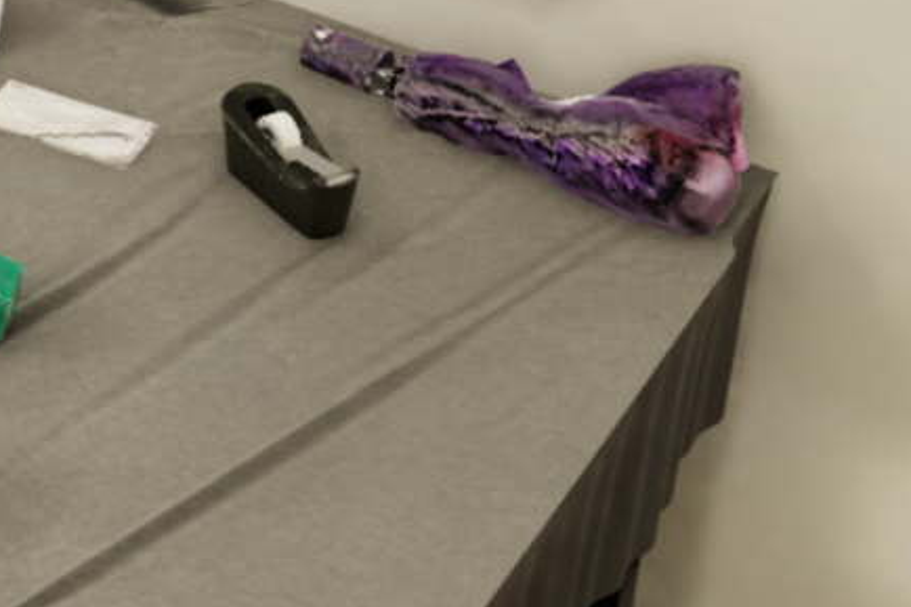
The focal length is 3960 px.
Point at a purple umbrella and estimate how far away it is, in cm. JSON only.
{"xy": [670, 143], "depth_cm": 328.6}
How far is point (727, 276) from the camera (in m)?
3.389
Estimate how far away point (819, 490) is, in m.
3.581
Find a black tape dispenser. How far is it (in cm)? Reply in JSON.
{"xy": [318, 183], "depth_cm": 322.6}
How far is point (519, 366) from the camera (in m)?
3.170
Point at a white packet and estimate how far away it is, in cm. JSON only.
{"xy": [114, 150], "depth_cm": 333.2}
